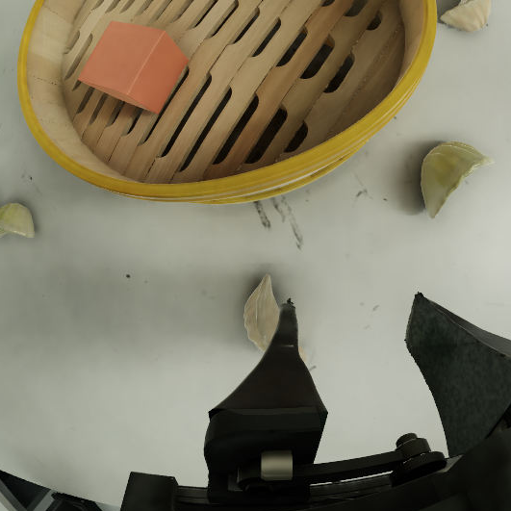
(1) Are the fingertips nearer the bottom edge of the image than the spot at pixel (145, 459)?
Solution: no
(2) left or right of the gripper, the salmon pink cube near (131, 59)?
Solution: left
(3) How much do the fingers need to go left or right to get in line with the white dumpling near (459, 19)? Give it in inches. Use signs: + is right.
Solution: +3.5
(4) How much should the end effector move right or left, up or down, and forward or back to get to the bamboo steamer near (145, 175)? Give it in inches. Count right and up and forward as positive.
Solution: (-4.0, +2.1, +2.1)
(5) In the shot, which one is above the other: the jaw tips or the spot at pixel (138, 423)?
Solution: the jaw tips
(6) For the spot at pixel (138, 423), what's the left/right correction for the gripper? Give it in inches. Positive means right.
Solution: -5.5
